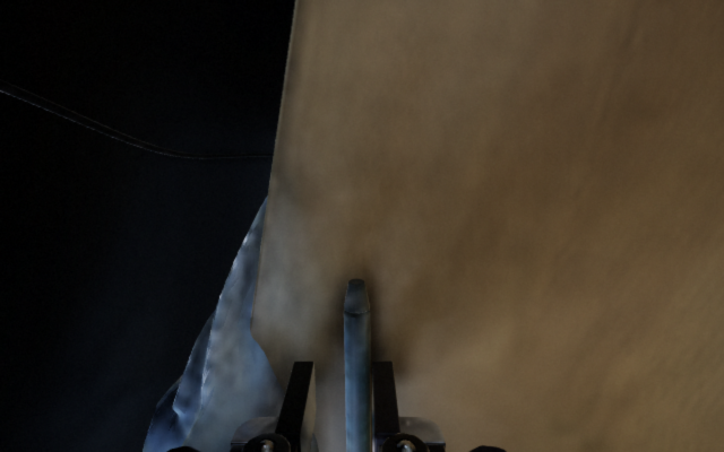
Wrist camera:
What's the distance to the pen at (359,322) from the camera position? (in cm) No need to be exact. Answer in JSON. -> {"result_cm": 14}
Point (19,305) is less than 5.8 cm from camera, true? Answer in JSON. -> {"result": false}
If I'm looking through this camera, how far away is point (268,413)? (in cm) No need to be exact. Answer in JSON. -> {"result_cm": 15}
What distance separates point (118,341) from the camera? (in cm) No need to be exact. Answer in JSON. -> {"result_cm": 15}
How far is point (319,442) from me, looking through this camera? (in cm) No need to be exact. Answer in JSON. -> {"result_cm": 17}
